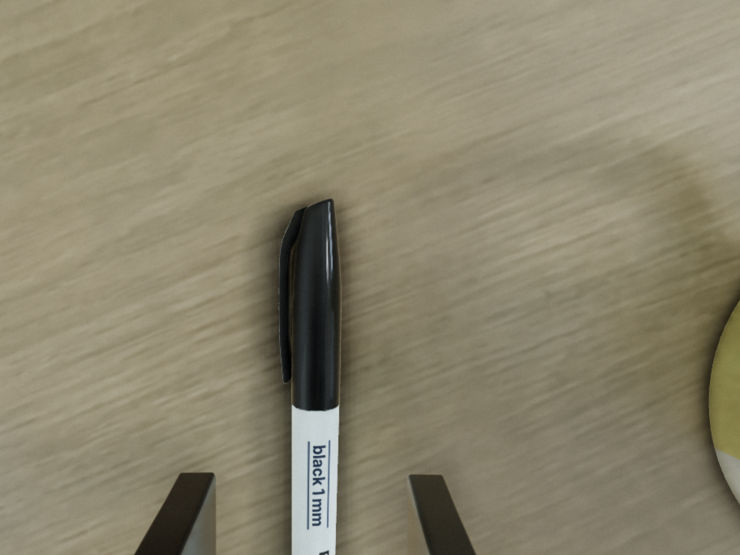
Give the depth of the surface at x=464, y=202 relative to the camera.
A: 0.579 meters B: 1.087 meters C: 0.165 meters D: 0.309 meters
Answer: C
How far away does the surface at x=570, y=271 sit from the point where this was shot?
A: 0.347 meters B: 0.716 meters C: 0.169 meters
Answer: C
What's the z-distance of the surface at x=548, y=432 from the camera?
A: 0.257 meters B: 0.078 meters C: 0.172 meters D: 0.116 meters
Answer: C
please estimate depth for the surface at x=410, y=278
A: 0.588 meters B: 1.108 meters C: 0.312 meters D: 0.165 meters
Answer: D
